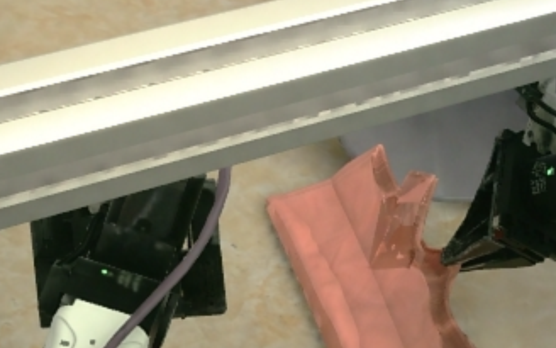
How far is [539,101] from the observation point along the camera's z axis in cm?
204.2

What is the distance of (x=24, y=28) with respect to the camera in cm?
234.3

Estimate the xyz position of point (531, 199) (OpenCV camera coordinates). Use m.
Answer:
(0.213, 0.021, 2.029)

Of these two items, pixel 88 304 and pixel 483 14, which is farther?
pixel 88 304

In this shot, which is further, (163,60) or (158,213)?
(158,213)

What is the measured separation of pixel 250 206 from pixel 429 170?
0.643 feet

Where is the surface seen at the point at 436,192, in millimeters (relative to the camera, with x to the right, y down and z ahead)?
(152, 18, 2310)

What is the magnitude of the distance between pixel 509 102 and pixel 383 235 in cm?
29.1

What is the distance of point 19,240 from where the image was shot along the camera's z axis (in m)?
2.140

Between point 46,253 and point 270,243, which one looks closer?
point 46,253

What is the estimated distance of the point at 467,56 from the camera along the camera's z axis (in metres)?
0.897

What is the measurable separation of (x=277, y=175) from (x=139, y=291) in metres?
0.721

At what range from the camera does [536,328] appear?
222.5 centimetres

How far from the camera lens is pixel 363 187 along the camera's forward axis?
219.6cm

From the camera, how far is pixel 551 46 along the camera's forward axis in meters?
0.942

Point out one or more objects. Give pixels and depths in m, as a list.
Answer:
- pink cloth (356, 303): 2.140 m

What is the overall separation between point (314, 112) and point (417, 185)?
4.171 ft

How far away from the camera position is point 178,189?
63.47 inches
